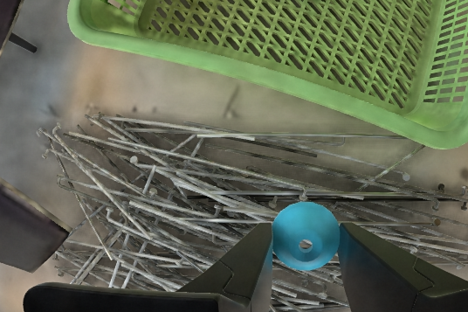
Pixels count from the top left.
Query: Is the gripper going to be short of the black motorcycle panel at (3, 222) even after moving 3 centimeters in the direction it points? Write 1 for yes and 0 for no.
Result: 1
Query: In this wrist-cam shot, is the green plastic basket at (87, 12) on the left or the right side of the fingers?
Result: left
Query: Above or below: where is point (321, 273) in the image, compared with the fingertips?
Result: below
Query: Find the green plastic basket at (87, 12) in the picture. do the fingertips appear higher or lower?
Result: lower
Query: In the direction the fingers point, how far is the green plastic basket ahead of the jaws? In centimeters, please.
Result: 11 centimeters
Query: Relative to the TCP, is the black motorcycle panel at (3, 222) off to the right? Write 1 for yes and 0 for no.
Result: 0
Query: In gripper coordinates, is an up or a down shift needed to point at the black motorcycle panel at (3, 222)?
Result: down
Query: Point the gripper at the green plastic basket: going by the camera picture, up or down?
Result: up
